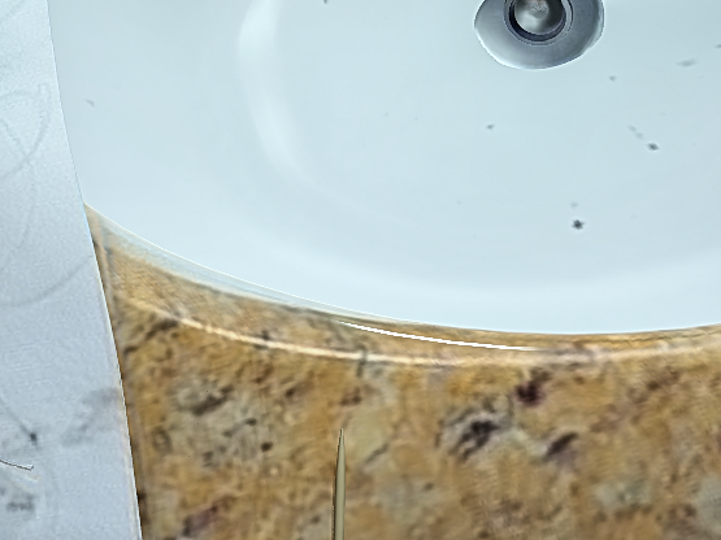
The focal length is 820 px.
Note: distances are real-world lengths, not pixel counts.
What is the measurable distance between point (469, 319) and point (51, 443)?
125mm

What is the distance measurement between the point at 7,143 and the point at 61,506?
2.90 inches

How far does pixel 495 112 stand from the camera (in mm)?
341

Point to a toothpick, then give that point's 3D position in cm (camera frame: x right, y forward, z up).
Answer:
[337,531], at (-0.4, 15.5, -5.0)

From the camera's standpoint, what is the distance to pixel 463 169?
0.322m

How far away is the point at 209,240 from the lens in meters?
0.245

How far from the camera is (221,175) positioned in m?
0.290

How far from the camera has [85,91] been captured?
23.7cm

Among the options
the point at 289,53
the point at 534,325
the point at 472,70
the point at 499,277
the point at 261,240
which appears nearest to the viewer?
the point at 534,325

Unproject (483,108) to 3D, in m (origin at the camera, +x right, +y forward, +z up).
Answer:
(0.051, 0.342, 0.067)

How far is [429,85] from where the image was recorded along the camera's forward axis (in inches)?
13.48

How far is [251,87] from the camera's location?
0.312 metres

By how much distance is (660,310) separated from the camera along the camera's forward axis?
237 millimetres

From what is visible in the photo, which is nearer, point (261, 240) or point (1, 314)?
point (1, 314)

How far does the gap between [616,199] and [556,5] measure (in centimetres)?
9.7

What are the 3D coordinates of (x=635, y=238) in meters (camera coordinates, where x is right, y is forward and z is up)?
(0.101, 0.302, 0.012)

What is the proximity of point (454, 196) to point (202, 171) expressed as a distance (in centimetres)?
9.6
